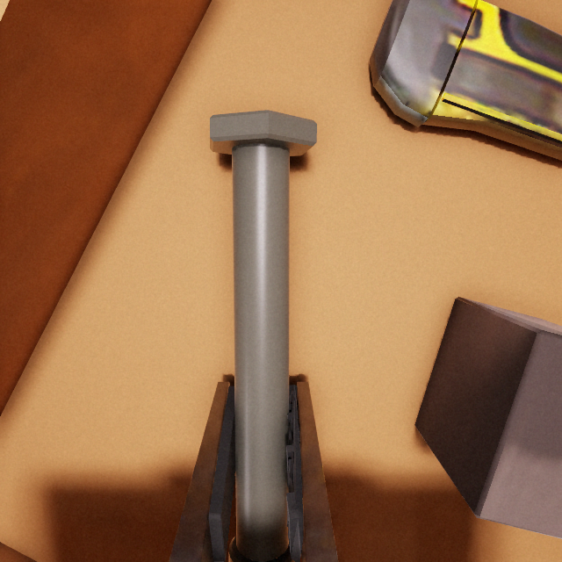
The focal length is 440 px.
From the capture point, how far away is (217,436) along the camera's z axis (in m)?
0.13

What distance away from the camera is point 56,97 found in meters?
0.10

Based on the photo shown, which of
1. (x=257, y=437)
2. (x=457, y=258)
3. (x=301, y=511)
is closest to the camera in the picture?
(x=301, y=511)

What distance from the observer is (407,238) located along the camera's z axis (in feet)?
0.51

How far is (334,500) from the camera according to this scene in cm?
16.8

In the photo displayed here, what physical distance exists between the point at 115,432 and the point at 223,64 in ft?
0.45

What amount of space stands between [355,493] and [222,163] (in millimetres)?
133

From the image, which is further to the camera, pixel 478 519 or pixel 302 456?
pixel 478 519

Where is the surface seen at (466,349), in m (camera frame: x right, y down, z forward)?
(0.059, 0.022, 0.139)

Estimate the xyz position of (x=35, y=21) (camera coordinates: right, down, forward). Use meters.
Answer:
(-0.045, -0.047, 0.079)

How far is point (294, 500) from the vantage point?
10.8cm

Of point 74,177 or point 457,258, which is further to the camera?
point 457,258

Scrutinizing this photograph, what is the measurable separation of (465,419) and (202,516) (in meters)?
0.08

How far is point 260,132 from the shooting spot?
0.368 ft

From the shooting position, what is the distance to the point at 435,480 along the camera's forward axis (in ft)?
0.55

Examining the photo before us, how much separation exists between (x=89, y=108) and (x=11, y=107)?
0.092 feet

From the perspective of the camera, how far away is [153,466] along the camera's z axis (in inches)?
6.55
